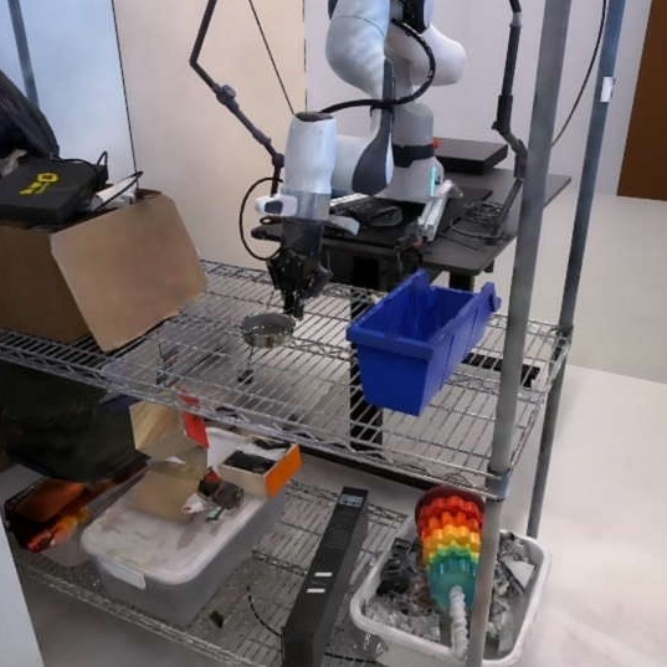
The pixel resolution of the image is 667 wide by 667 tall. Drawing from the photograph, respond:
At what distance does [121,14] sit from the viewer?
2.072 metres

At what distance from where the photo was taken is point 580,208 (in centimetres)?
123.9

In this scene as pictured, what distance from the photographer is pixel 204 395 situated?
2521mm

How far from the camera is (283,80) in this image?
292.3 centimetres

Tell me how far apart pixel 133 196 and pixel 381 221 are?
0.644 m

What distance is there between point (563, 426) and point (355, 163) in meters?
1.425

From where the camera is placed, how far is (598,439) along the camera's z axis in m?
2.255

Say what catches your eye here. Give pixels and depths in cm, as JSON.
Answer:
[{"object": "open orange box", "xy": [283, 463], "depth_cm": 155.9}, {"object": "silver pan", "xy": [276, 332], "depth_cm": 128.3}, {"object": "long black box", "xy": [309, 644], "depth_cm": 126.3}, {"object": "cardboard box", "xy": [50, 281], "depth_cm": 125.9}, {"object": "blue plastic bin", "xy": [427, 347], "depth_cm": 98.5}, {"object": "black case", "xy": [40, 183], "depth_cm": 133.3}]

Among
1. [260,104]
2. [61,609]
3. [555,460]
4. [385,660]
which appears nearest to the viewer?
[385,660]

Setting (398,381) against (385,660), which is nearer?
(398,381)

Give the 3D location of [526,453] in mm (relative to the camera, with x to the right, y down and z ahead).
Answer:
(603, 377, 2186)

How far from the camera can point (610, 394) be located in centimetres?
250.6

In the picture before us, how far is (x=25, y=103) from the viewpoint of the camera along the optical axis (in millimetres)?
1561

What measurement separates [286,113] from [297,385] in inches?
46.80

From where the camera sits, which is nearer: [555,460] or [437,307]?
[437,307]

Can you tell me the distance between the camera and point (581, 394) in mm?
2507

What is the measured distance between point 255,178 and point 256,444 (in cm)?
153.6

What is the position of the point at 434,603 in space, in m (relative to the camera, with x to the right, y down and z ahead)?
(0.196, 0.526, 1.355)
